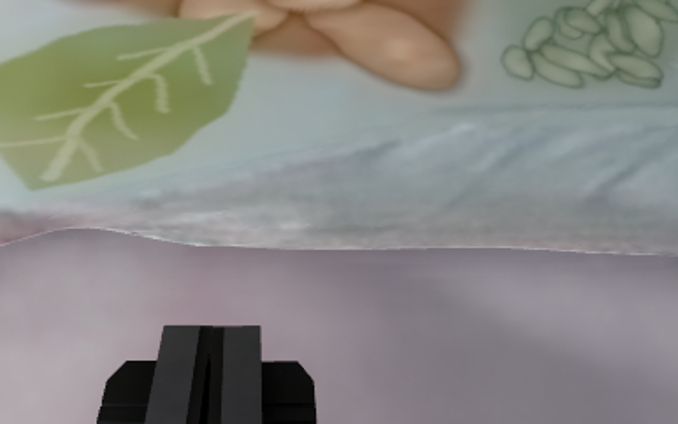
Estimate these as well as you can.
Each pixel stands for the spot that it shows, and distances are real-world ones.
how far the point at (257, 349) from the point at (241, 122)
about 4.0 centimetres

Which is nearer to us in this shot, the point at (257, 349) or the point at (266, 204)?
the point at (257, 349)

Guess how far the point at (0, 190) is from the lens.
about 20.1 centimetres

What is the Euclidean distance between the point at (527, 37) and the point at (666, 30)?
about 2.0 centimetres

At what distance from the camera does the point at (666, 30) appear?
about 19.2 centimetres

